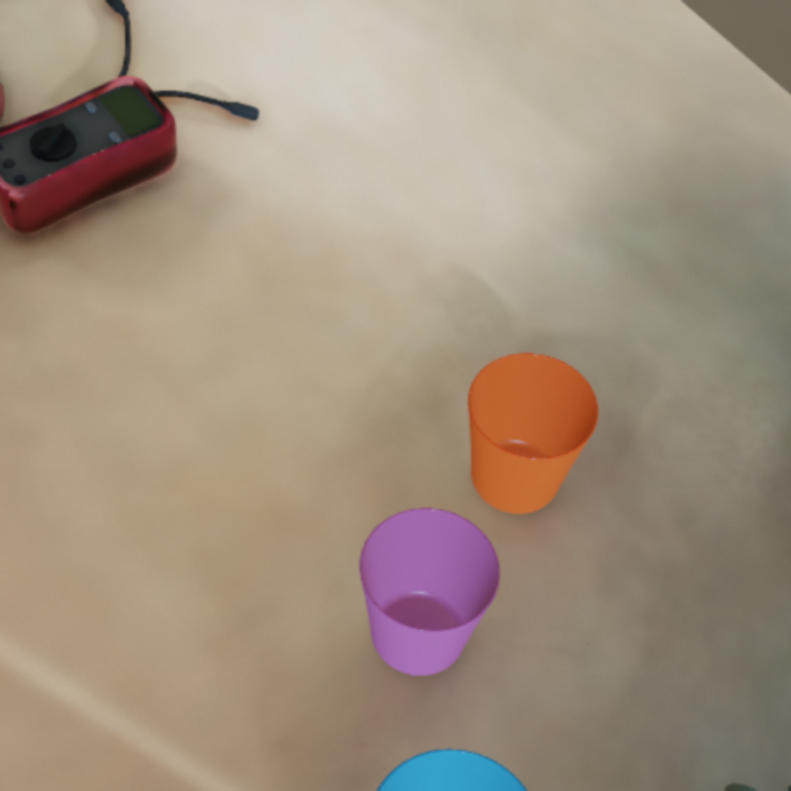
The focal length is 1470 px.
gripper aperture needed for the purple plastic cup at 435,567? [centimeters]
In reality, the purple plastic cup at 435,567 is 7.8 cm wide.
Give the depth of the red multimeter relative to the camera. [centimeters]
The distance from the camera to the red multimeter comes out to 106.0 cm.
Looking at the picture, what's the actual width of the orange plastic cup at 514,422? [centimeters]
The orange plastic cup at 514,422 has a width of 7.6 cm.
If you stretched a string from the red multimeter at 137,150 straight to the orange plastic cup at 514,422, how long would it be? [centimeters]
Straight-line distance, the red multimeter at 137,150 to the orange plastic cup at 514,422: 33.7 cm.
